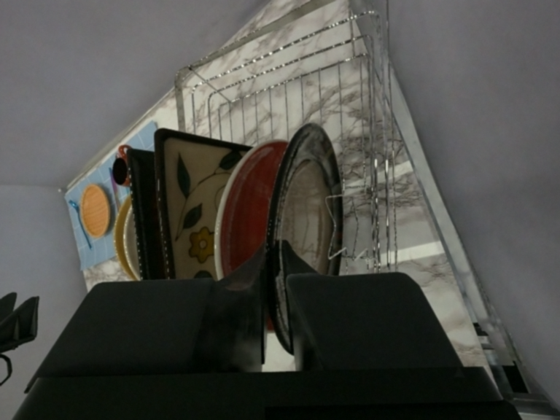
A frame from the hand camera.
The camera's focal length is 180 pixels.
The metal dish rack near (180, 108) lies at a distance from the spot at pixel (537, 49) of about 38.7 cm.
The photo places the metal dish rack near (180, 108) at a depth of 30.9 cm.
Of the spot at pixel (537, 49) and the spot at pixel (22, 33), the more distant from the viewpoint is the spot at pixel (22, 33).
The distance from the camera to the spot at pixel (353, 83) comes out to 29.7 cm.
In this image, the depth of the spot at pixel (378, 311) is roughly 2.7 cm.
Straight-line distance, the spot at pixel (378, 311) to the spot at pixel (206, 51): 57.5 cm.
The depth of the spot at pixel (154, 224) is 18.6 cm.
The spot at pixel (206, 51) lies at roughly 42.0 cm from the camera.
